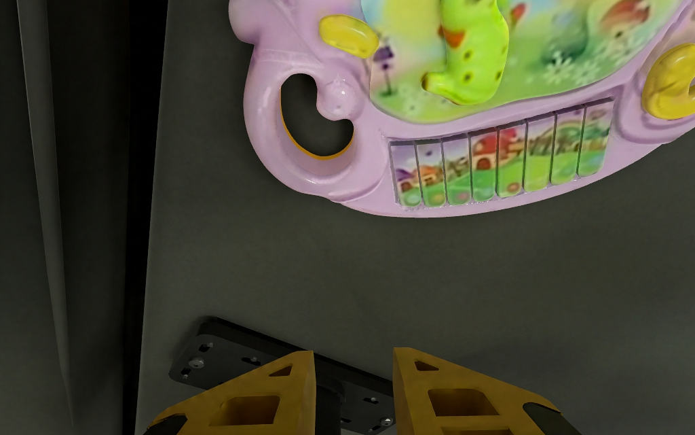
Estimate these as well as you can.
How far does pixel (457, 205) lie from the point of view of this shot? 185 millimetres
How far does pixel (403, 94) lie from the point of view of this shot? 138 millimetres
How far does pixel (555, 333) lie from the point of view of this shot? 282 millimetres
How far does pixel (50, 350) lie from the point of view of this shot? 266 millimetres
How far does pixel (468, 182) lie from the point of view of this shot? 172 millimetres
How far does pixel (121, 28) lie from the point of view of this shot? 222 millimetres
